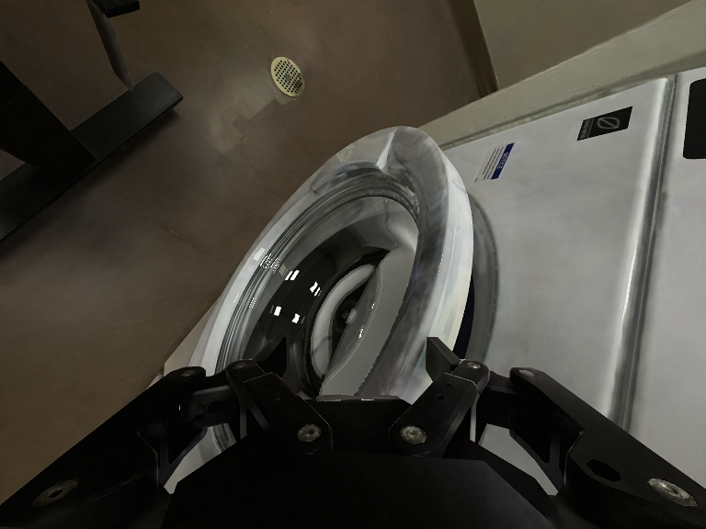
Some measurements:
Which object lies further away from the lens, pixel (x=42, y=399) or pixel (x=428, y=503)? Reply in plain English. In terms of distance to the camera, between pixel (x=42, y=399) and pixel (x=428, y=503) the larger belongs to pixel (x=42, y=399).
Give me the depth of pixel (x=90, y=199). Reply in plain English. The distance from the camera to pixel (x=90, y=199) is 59.6 centimetres.
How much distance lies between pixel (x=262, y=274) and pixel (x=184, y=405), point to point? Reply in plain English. Measured point to point, pixel (x=262, y=274) and pixel (x=184, y=405) are 43.0 centimetres apart.
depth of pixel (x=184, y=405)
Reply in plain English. The range from the camera to pixel (x=184, y=405) is 9.1 centimetres.
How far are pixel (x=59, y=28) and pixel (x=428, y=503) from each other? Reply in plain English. Going straight from pixel (x=59, y=28) to pixel (x=428, y=503) covers 104.0 centimetres.
